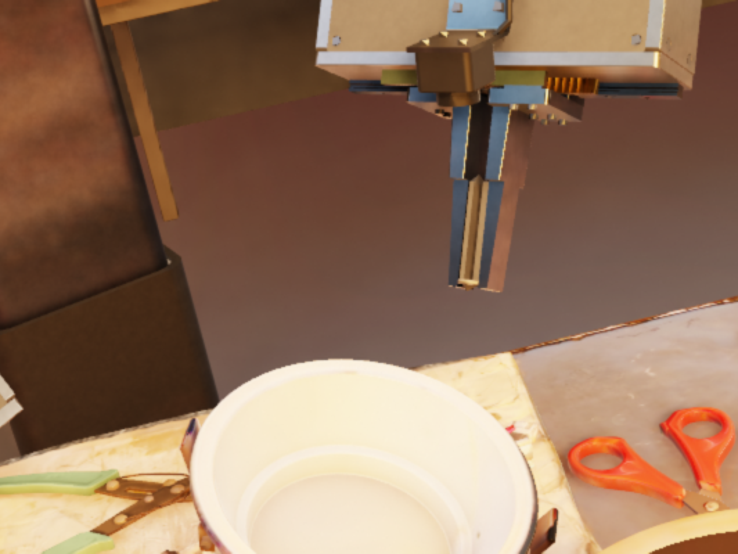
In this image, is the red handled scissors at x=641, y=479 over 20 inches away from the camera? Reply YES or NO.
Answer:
YES
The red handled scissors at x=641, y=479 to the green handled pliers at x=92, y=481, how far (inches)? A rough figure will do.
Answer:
about 12 inches
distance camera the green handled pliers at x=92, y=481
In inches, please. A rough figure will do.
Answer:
about 33 inches
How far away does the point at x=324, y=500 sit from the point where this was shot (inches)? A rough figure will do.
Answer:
about 23 inches
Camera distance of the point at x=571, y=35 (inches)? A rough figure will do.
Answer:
about 23 inches
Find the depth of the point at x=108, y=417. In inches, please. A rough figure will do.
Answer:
about 45 inches
